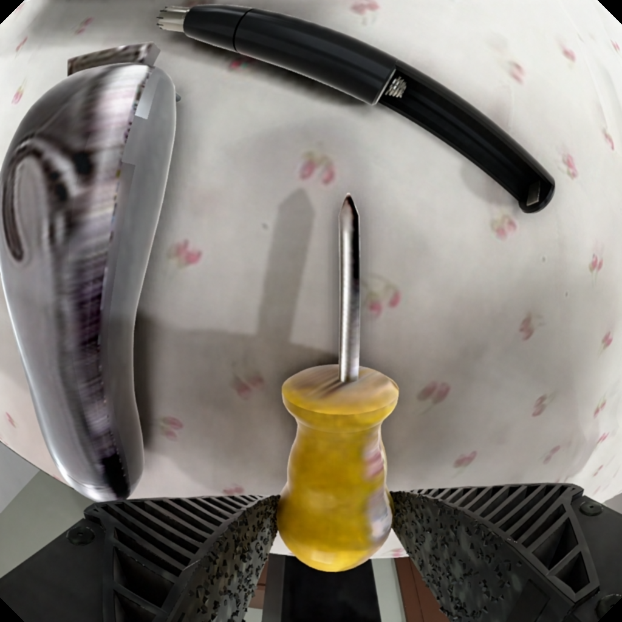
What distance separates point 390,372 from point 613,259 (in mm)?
100

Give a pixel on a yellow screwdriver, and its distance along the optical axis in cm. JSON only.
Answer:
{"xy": [350, 480], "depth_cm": 5.5}

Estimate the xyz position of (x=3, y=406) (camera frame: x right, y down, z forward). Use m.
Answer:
(-0.161, 0.050, 0.085)

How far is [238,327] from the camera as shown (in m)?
0.073

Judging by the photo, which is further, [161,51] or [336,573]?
[336,573]

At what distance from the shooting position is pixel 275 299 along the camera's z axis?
0.233ft

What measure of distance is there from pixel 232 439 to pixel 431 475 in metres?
0.070

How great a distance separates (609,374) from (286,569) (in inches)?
18.07

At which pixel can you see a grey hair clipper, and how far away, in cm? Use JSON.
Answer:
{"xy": [52, 238], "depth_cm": 3.4}

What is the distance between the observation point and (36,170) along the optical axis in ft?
0.097

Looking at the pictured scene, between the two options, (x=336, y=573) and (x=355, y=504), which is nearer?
(x=355, y=504)

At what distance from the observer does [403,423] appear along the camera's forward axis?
80 millimetres

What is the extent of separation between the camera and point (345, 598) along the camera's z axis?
0.274 m

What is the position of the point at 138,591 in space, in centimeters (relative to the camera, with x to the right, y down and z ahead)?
(-2.6, 4.3, 2.4)

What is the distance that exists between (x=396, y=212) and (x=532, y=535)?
0.072m

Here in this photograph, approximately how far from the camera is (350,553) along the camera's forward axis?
0.053 meters

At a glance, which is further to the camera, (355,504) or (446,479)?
(446,479)

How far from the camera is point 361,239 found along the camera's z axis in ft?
0.221

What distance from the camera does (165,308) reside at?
0.072 meters
